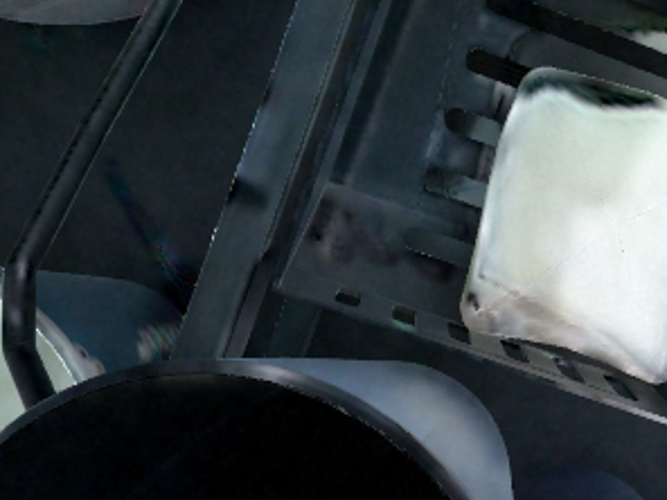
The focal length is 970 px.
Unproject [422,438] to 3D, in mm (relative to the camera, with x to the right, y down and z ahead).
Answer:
(11, 23, 118)

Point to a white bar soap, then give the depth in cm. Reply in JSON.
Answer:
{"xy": [591, 228], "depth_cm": 20.4}

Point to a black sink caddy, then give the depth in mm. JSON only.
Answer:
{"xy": [377, 138], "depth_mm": 221}

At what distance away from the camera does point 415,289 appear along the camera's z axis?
0.223m

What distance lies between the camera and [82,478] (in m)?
0.156

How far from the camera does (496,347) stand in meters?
0.203

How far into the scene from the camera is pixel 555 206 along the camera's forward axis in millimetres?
204

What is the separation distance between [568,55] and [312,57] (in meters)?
0.063

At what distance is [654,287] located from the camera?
0.201 metres

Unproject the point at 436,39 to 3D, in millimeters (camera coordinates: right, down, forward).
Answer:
(24, -48, 218)

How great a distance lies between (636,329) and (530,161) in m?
0.043

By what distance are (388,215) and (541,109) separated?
0.143ft

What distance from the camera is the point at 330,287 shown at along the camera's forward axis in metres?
0.214

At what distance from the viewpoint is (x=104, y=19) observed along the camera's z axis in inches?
11.84

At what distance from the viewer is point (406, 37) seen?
0.219 m
